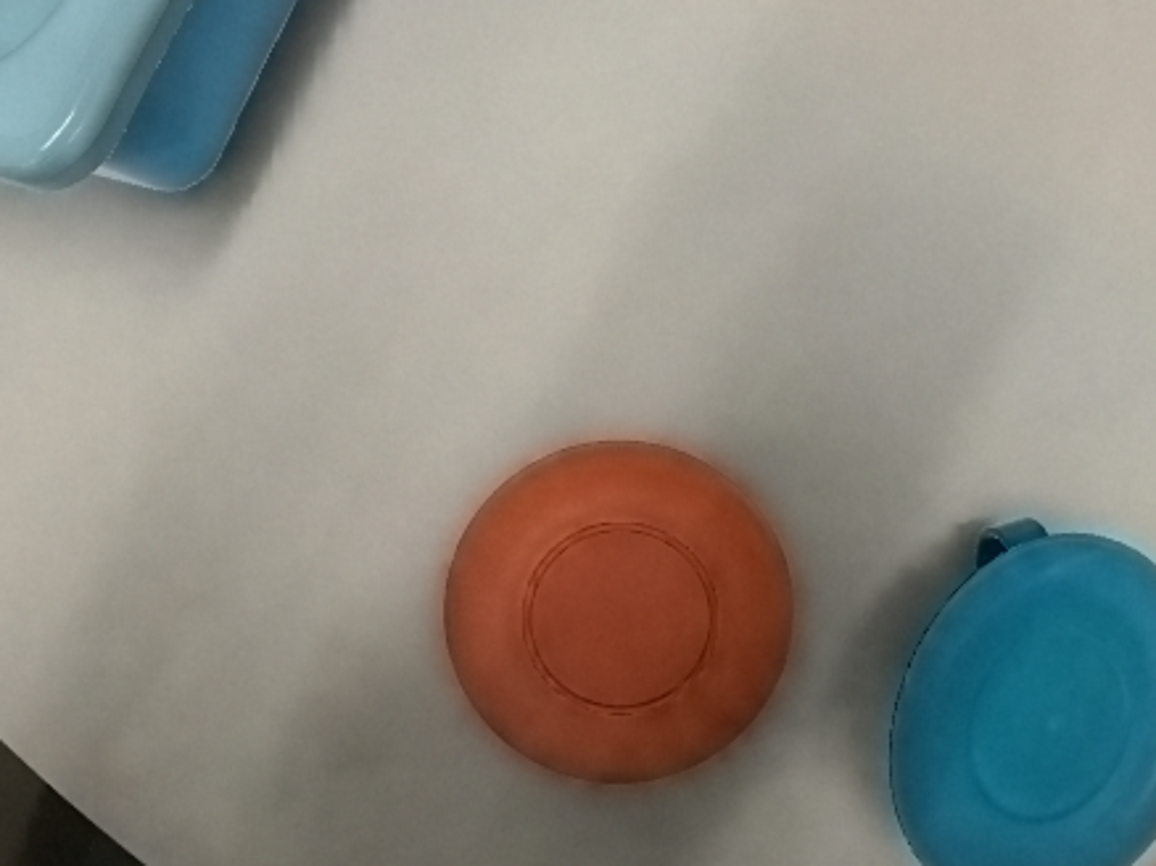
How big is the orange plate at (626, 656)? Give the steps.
Physical size ≈ 9.7 cm
Opposite edges: (496, 733), (741, 488)
Size in pixels = sqrt((741 - 496)^2 + (733 - 488)^2) = 346 px
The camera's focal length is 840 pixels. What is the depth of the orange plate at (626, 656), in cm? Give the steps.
Distance from the camera = focal length * physical size / size in pixels = 840 * 9.7 / 346 = 23.5 cm
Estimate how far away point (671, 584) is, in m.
0.222
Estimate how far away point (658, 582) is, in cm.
22.2
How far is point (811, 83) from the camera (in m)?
0.248
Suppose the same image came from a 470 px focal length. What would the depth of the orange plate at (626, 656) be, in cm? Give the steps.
Distance from the camera = focal length * physical size / size in pixels = 470 * 9.7 / 346 = 13.2 cm
